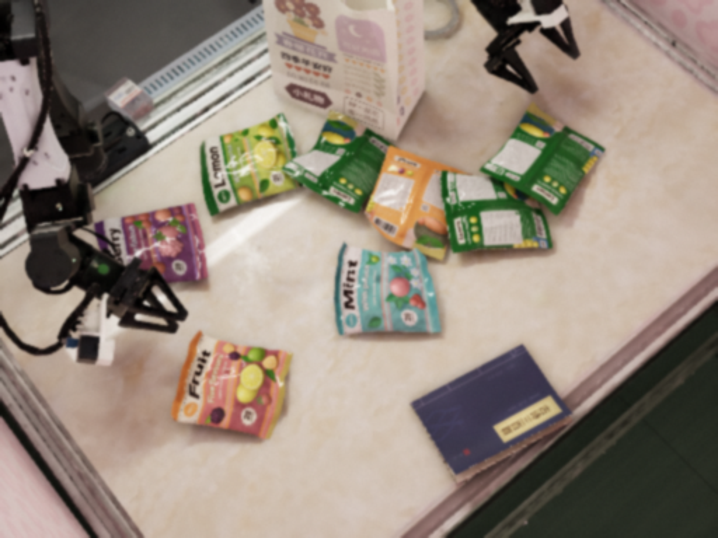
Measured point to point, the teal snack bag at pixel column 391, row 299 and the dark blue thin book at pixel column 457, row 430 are 0.7 feet apart.
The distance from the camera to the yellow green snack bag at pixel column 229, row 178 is 5.2 feet.
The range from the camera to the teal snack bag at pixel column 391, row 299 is 4.9 feet.
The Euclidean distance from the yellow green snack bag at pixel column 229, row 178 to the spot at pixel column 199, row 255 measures 0.4 feet.
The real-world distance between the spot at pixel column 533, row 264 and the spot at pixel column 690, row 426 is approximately 2.9 feet.
